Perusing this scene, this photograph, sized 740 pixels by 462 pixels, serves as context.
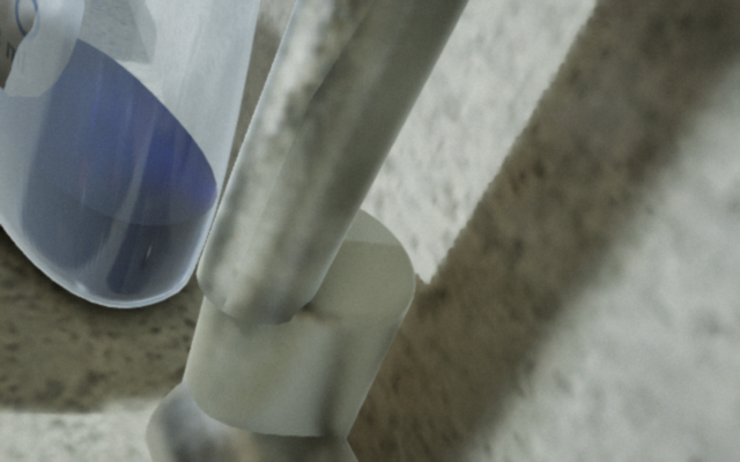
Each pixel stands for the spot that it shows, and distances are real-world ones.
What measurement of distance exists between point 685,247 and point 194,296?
0.214 metres

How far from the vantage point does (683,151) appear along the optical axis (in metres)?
0.128

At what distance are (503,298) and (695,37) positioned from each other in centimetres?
6.8

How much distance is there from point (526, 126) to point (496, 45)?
2.2 cm

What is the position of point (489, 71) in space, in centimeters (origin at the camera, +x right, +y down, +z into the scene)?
(2.8, -3.7, 17.1)

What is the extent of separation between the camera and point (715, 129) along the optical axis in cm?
12.3

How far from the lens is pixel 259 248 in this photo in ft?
0.440

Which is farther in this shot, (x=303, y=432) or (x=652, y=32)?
(x=303, y=432)

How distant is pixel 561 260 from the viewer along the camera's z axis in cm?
15.2

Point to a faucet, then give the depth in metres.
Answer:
(345, 74), 0.111 metres

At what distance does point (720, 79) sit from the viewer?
0.122m

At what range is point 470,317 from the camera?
0.176 meters

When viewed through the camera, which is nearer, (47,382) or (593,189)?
(593,189)

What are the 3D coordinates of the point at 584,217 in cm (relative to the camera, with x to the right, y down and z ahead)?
(4.3, -0.3, 14.6)

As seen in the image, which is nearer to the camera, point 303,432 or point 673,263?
point 673,263

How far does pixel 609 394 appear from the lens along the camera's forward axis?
141 millimetres

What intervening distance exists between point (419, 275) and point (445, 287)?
0.012m

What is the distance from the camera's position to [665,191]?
131 mm
